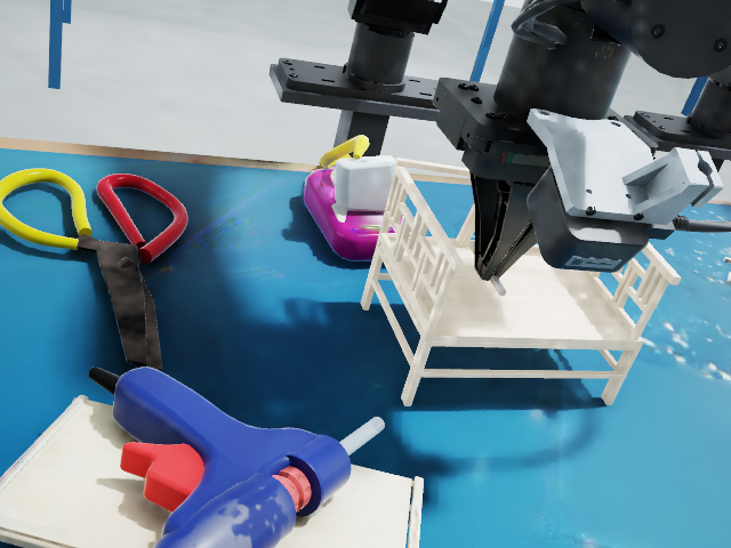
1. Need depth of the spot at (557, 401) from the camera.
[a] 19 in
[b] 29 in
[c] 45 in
a
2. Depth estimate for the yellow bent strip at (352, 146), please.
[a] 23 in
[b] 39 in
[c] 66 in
a
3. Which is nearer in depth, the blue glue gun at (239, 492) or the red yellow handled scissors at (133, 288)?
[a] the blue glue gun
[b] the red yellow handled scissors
a
